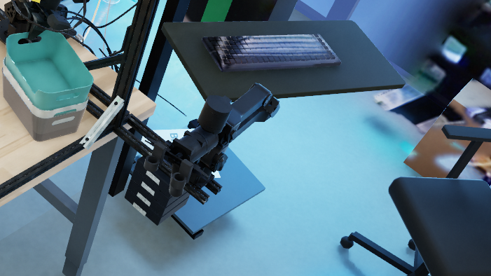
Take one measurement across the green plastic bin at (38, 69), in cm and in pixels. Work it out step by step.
True size: about 20.9 cm
Edges: (22, 33), (73, 105)
Size in pixels = sqrt((73 - 22)^2 + (105 - 33)^2) = 88 px
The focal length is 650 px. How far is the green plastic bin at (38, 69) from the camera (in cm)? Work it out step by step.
Distance from the camera = focal length * true size / size in pixels = 650 * 20.9 / 88 = 154.4 cm
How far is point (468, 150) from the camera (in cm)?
249.9
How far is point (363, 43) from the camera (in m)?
2.15
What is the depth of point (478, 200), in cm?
252.3
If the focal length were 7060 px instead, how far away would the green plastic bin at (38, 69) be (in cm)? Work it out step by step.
Distance from the camera = focal length * true size / size in pixels = 7060 * 20.9 / 88 = 1676.8 cm
